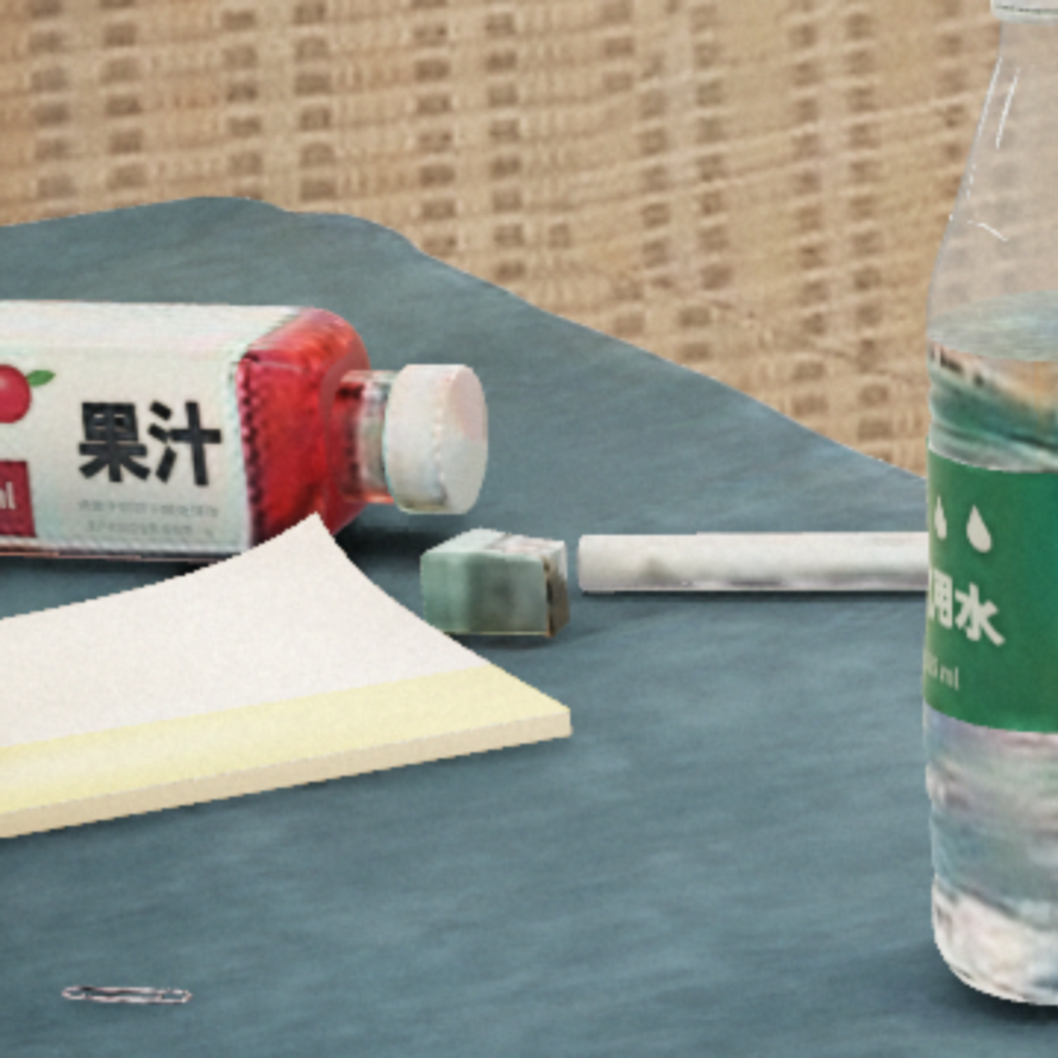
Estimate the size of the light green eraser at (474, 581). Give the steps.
Real size ≈ 3.6 cm
Edges: (423, 579), (566, 585)
Size in the image = √((566 - 423)² + (585 - 579)²) = 143 px
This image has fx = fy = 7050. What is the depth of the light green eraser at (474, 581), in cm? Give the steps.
Distance = focal length · real size / size in the image = 7050 · 3.6 / 143 = 177.5 cm
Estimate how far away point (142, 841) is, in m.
1.607
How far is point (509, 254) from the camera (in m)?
2.385
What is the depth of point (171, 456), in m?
1.815
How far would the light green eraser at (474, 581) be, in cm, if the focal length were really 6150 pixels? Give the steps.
Distance = focal length · real size / size in the image = 6150 · 3.6 / 143 = 154.8 cm
